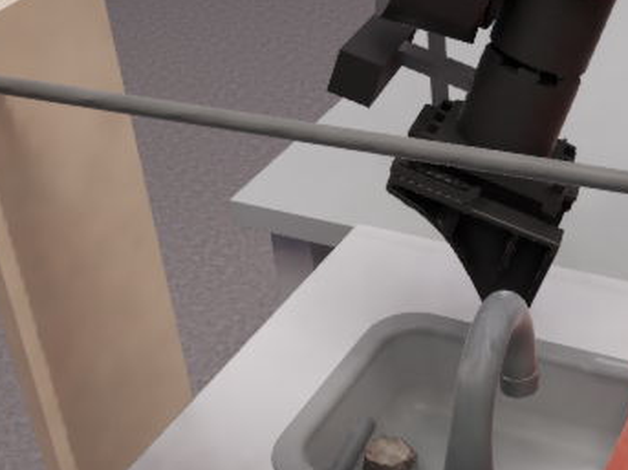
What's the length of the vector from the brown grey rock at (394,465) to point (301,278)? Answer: 29.7 centimeters
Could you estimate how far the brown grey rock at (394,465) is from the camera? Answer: 80.1 centimeters
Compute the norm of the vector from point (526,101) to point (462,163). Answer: 18.0 centimeters
